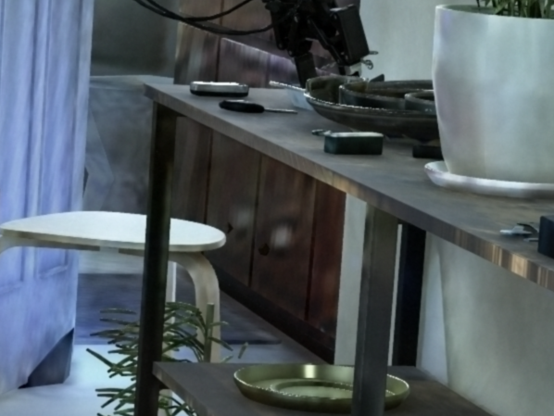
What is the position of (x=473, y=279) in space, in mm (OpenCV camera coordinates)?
(234, 85, 3395)

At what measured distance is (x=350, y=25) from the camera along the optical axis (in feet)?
10.362

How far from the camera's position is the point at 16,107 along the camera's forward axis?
5.173m

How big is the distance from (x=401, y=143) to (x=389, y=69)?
2.479 ft

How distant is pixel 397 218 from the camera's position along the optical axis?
2604 mm

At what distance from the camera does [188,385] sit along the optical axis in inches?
131.15

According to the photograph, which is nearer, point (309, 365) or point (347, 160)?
point (347, 160)

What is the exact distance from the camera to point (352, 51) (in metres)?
3.162

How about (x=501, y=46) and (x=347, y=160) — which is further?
(x=347, y=160)

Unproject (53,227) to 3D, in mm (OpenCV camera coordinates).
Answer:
(-327, 28, 4180)

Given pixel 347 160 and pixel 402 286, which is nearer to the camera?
pixel 347 160

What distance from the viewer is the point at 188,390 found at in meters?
3.304

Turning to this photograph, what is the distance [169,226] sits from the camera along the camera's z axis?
3447mm

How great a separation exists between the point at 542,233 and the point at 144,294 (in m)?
1.290

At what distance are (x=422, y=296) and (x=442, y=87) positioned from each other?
99.1 cm

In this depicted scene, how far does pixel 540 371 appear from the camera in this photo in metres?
3.180

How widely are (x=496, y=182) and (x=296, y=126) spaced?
53.8cm
